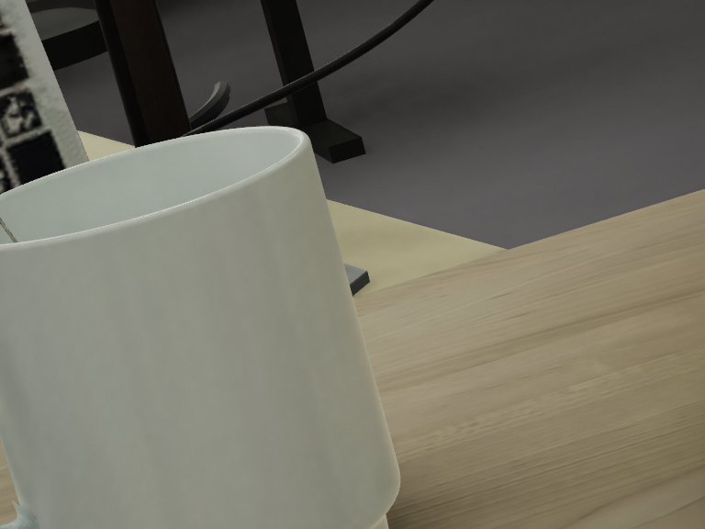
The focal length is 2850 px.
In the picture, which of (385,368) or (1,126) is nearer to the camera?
(385,368)

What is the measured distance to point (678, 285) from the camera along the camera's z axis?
0.752 meters

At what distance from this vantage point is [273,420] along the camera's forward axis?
0.566 metres

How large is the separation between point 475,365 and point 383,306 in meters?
0.088

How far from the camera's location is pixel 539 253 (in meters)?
0.823

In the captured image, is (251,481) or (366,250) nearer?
(251,481)

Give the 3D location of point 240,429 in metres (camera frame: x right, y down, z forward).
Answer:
(-0.022, 0.033, 0.563)

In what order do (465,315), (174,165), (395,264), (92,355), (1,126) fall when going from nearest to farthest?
(92,355), (174,165), (465,315), (1,126), (395,264)

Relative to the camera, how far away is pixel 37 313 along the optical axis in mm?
560

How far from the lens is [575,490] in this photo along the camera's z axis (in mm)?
613

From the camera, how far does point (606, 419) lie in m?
0.656

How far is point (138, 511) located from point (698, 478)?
121mm

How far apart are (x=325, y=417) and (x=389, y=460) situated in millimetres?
27

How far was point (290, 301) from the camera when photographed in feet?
1.862

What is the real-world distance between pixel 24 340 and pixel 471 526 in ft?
0.355

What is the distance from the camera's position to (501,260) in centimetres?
82.7

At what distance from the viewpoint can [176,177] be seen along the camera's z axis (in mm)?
625

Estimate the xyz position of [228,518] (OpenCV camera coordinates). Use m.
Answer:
(-0.025, 0.050, 0.565)

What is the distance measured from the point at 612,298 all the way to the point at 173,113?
68.4cm

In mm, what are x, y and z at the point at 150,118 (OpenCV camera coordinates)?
(-100, -72, 1413)

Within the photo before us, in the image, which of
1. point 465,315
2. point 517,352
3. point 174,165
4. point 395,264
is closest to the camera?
point 174,165

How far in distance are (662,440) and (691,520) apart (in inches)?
2.18

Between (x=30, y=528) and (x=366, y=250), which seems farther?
(x=366, y=250)
